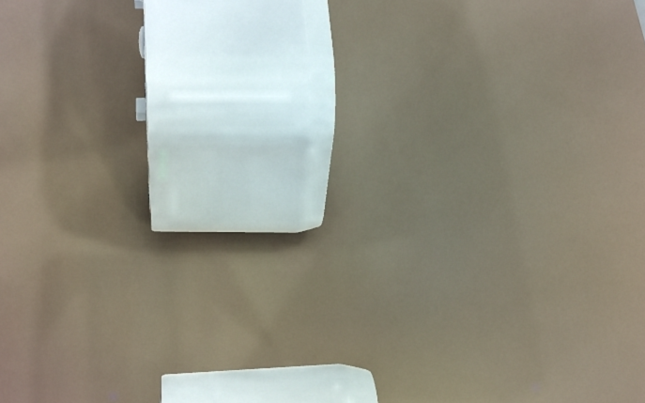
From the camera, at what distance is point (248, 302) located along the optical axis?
0.415 metres

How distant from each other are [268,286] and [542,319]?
76 mm

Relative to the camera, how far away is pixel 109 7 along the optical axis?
18.46 inches

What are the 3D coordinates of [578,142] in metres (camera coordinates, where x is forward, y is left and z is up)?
(0.456, -0.076, 0.018)

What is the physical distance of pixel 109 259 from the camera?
418 mm

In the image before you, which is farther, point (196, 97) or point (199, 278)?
point (199, 278)

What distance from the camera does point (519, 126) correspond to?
0.457 meters

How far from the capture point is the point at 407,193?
1.443ft

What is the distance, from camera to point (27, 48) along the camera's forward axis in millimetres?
457

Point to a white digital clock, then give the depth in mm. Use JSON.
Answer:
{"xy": [207, 95], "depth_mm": 371}

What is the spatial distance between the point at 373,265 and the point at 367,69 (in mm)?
70

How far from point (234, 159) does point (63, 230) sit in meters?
0.065

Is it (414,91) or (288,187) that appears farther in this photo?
(414,91)

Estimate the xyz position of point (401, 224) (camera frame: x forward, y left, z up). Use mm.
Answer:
(433, -22, -6)

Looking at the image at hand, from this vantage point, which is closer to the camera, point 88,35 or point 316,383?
point 316,383

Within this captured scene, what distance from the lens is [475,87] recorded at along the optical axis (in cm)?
46.4

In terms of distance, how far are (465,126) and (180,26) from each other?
11.2 centimetres

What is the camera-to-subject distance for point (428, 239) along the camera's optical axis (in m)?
0.431
